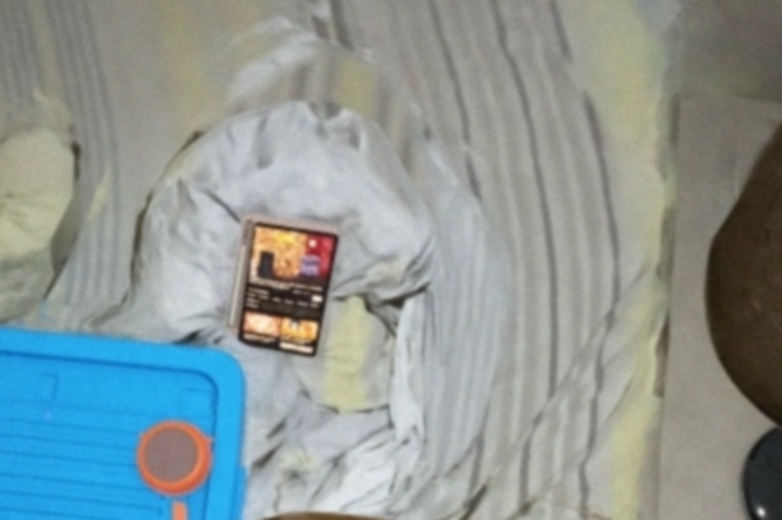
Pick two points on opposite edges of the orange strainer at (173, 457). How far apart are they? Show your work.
Real size ≈ 12.9 cm
Edge pixels: (167, 496), (180, 421)
Size in the image = sqrt((180 - 167)^2 + (496 - 421)^2) = 76 px
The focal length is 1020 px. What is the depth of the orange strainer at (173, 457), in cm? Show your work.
Depth = focal length * real size / size in the image = 1020 * 12.9 / 76 = 173.1 cm
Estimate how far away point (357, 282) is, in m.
1.907
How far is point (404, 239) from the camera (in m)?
1.858
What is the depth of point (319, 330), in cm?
194.2
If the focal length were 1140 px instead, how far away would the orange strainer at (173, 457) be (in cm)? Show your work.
Depth = focal length * real size / size in the image = 1140 * 12.9 / 76 = 193.5 cm
